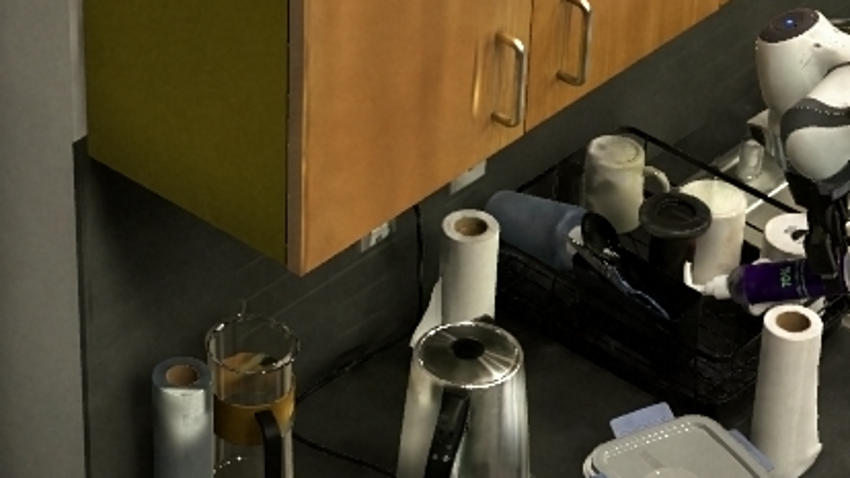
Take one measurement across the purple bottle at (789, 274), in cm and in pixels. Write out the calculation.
Physical size: about 4.5 cm
Opposite edges: (788, 260), (792, 299)
Size in the image = sqrt((792 - 788)^2 + (299 - 260)^2) = 39 px
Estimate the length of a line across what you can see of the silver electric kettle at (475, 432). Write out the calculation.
Physical size: about 14.0 cm
Opposite edges: (400, 435), (527, 431)
Size in the image = sqrt((527 - 400)^2 + (435 - 431)^2) = 127 px
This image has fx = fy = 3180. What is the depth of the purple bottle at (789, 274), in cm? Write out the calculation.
Depth = focal length * physical size / size in the image = 3180 * 4.5 / 39 = 366.9 cm
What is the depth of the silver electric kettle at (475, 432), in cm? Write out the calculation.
Depth = focal length * physical size / size in the image = 3180 * 14.0 / 127 = 350.6 cm
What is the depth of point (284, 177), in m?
3.067
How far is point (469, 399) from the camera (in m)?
3.407
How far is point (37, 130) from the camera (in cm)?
330.1
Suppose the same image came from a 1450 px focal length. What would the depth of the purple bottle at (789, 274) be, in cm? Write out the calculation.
Depth = focal length * physical size / size in the image = 1450 * 4.5 / 39 = 167.3 cm
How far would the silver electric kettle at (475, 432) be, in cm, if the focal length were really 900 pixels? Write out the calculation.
Depth = focal length * physical size / size in the image = 900 * 14.0 / 127 = 99.2 cm
